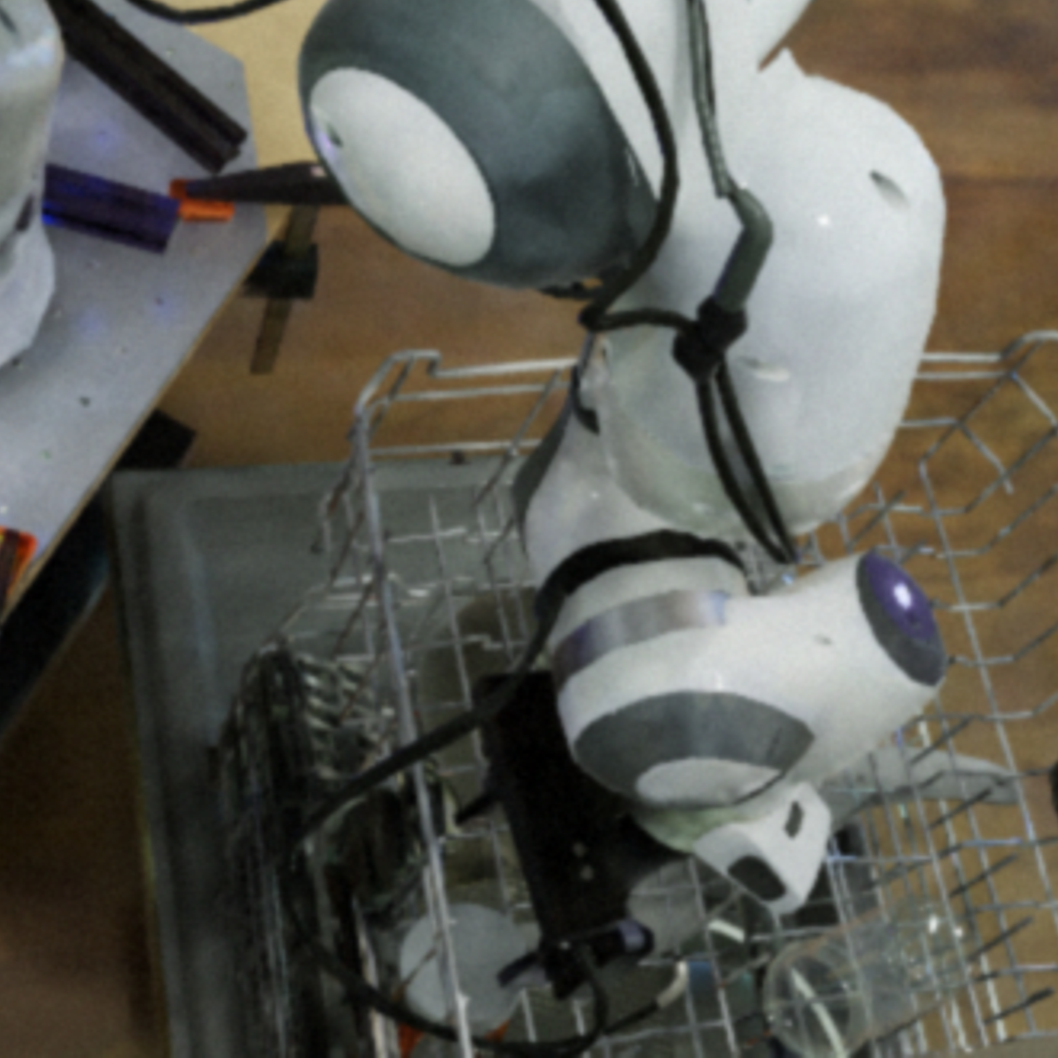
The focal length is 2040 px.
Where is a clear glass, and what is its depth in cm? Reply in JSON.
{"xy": [844, 995], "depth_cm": 113.6}
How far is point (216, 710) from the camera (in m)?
1.608
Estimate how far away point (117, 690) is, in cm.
179.5
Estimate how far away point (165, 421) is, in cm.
184.9
